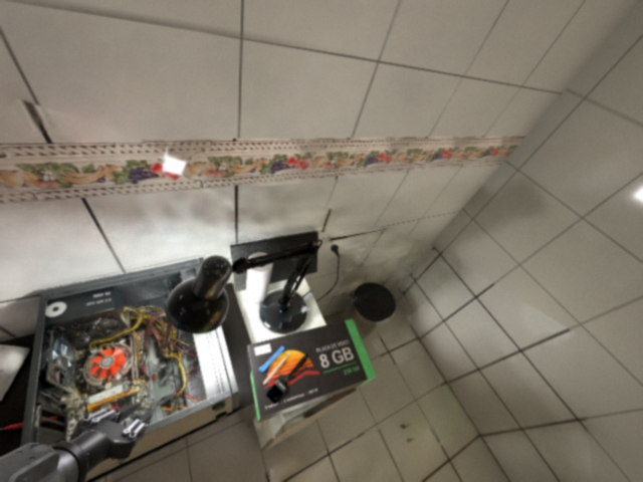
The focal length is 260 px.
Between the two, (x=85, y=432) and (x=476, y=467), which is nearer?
(x=85, y=432)

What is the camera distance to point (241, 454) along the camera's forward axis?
4.176 ft

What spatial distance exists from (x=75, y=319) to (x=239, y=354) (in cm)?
42.9

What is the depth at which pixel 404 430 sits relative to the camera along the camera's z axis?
150.7cm

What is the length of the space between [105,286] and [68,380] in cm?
23.3

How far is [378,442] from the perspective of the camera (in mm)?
1439

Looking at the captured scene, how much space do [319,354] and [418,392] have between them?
4.235 ft

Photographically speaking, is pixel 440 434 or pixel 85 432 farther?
pixel 440 434

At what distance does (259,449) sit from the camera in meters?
1.301

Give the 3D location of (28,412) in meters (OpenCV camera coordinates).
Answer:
(-0.567, 0.332, 0.512)

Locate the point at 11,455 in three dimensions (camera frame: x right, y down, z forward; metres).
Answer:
(-0.319, 0.221, 0.272)

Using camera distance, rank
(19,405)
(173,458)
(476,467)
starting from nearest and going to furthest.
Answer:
(19,405) < (173,458) < (476,467)

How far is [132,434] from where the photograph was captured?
16.02 inches

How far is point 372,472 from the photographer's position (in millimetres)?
1347

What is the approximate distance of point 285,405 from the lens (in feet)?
2.073

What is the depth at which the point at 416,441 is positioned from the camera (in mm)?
1485

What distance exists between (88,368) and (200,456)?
0.880 m
